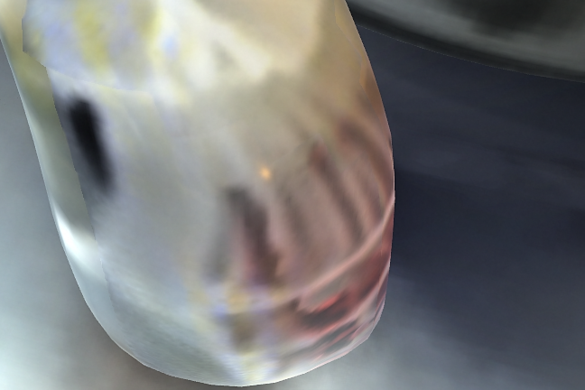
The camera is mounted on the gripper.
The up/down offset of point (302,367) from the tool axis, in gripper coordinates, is 1 inch down.
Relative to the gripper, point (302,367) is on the right.
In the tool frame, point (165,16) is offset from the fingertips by 0 inches left, 2 inches up and 1 inch forward.
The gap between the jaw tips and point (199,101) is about 2 inches.
